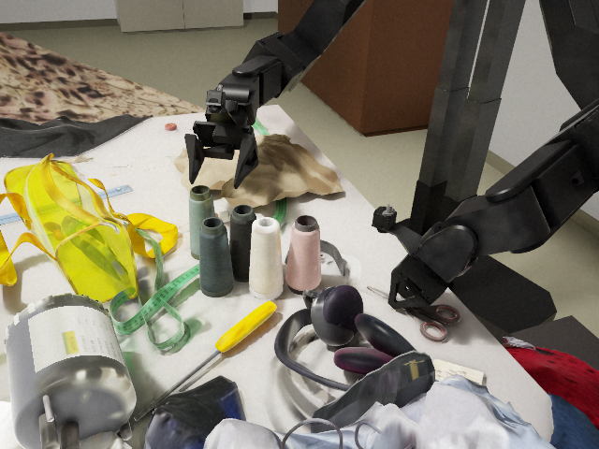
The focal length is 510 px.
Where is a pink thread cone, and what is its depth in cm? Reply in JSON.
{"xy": [307, 225], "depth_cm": 74.0}
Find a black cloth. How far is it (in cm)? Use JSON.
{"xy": [67, 132], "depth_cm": 114.7}
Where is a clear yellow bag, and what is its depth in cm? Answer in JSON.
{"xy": [49, 193], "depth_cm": 68.2}
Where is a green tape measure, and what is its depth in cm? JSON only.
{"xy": [149, 306], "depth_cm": 70.9}
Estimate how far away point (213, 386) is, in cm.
60.3
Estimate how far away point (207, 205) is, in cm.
78.0
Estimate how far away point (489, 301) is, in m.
1.522
